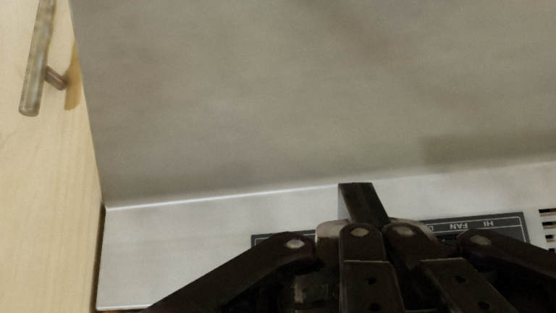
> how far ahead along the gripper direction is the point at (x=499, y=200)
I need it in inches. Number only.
2.3
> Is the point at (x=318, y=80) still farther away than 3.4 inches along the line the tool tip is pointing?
No.
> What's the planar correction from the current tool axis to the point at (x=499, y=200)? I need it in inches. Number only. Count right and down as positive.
(3.4, 0.9)
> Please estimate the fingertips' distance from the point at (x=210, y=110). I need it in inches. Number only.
3.7
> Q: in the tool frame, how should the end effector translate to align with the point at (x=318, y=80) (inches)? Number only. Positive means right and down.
(-0.4, -1.6)
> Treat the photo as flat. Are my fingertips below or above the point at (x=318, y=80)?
Below.
